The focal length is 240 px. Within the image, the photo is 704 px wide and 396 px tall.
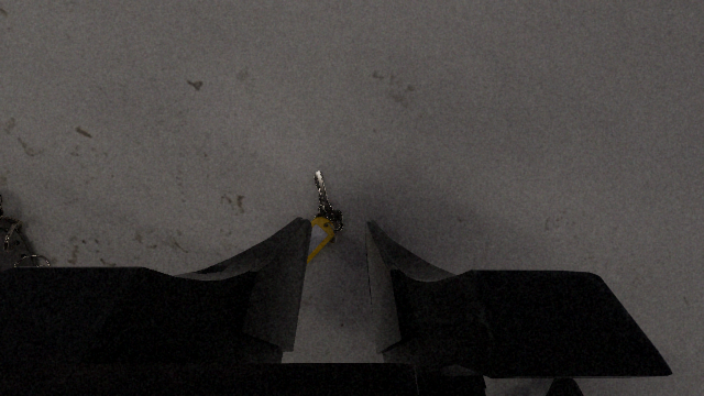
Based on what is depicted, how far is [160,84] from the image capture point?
187mm

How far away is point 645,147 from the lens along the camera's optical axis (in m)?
0.214

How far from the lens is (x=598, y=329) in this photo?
0.102ft

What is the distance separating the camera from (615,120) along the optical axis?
210 mm

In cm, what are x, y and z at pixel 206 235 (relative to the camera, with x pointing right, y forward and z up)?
(-11.9, 19.8, -3.1)

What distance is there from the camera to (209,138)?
19.2 cm

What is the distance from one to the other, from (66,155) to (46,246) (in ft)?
0.243

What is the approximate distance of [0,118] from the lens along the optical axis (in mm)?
183

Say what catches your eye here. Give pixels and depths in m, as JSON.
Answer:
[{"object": "key", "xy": [320, 229], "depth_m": 0.198}]

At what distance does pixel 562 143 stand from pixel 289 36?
0.244m

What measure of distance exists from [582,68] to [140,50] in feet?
1.168

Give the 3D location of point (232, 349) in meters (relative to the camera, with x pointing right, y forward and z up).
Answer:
(-0.031, 0.064, -0.040)

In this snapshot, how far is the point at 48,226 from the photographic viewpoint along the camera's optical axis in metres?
0.190

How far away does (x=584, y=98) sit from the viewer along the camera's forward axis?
20.7 centimetres

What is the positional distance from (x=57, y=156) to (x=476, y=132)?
332mm
